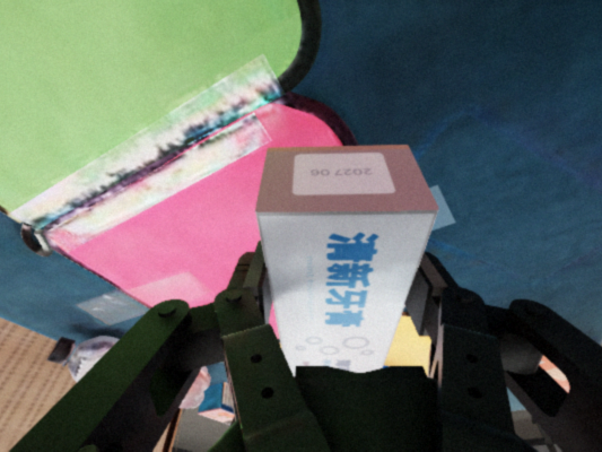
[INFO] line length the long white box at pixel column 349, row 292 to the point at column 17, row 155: 0.26 metres
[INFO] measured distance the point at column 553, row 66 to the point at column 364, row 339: 0.20 metres
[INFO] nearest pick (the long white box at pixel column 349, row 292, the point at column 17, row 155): the long white box at pixel column 349, row 292
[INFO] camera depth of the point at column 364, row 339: 0.15 metres
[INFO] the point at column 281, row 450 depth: 0.05 metres
